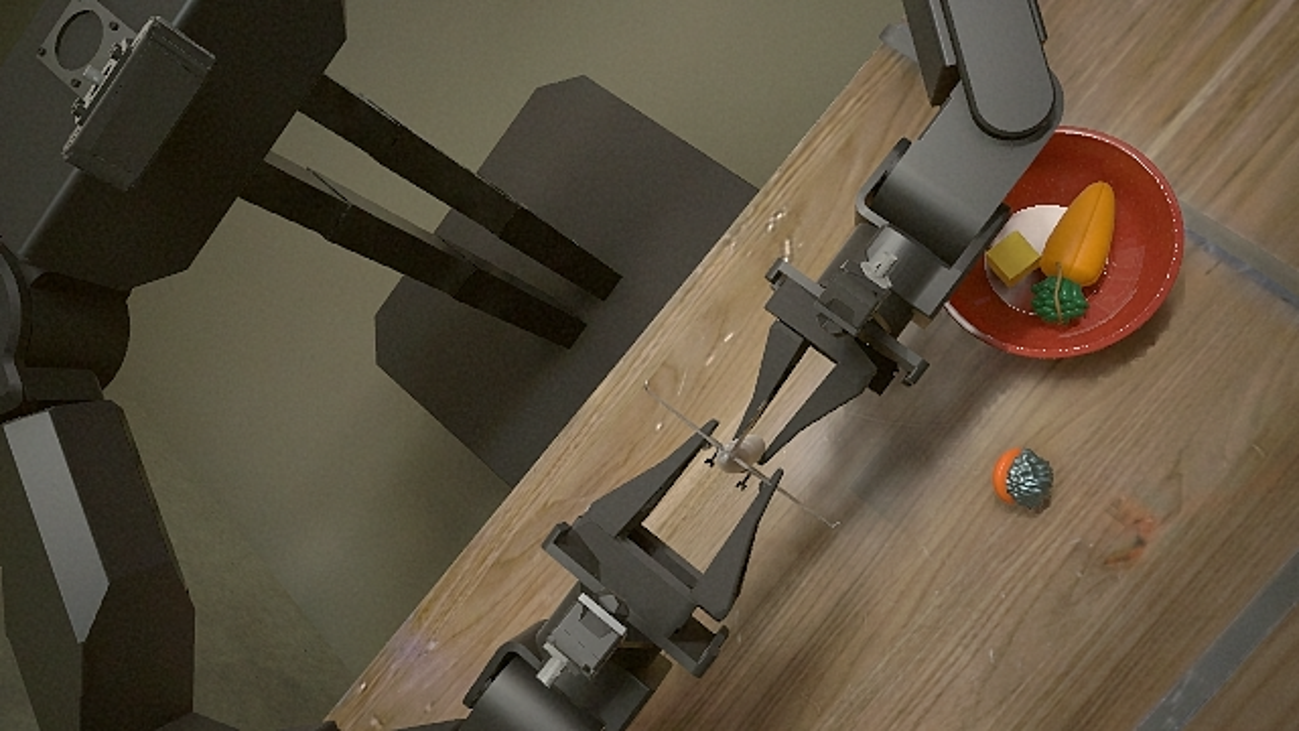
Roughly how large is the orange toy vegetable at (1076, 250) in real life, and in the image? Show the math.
Physical span ~ 10.4 cm
Endpoints: (1049, 322), (1102, 182)
Span in pixels = sqrt((1102 - 1049)**2 + (322 - 182)**2) = 150 px
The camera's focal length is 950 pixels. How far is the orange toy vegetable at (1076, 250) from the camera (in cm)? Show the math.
Distance = focal length * physical span / span in pixels = 950 * 10.4 / 150 = 65.9 cm
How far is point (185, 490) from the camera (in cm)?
195.9
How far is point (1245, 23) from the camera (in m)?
0.68
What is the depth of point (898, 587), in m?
0.70
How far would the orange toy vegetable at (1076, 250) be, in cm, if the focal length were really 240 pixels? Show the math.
Distance = focal length * physical span / span in pixels = 240 * 10.4 / 150 = 16.6 cm
